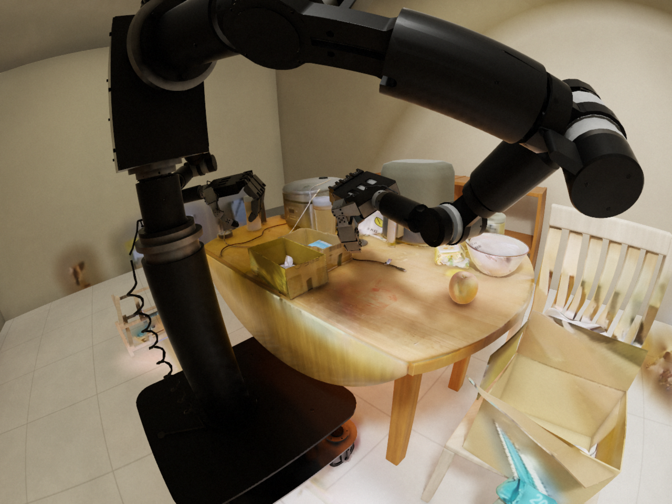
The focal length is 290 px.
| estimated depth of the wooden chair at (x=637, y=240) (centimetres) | 45.2 |
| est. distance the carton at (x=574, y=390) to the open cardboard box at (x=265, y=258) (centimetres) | 89.1 |
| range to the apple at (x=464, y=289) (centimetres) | 62.1 |
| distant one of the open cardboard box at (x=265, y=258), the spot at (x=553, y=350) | open cardboard box at (x=265, y=258) |
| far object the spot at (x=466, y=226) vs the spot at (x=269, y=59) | spot at (x=466, y=226) |
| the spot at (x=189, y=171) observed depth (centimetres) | 102.6 |
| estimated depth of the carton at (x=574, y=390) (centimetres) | 48.4 |
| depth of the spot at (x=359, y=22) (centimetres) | 17.4 |
